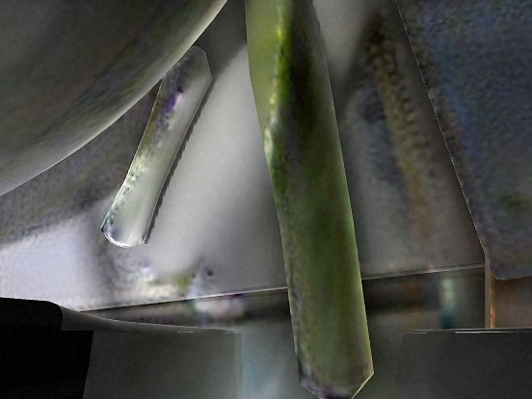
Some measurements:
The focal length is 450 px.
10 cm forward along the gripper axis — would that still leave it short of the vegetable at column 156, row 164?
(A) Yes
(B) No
(B)
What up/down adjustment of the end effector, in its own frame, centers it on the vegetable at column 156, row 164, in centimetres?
Up 1.1 cm.
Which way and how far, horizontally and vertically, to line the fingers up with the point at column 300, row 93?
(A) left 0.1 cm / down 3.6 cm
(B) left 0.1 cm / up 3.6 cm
(B)
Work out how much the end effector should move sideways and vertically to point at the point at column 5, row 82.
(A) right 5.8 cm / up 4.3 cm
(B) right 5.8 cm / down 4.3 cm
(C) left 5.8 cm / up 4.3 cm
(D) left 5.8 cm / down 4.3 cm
(C)
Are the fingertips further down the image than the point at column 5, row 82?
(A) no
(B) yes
(B)
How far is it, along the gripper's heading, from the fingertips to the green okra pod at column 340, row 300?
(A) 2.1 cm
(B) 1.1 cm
(A)
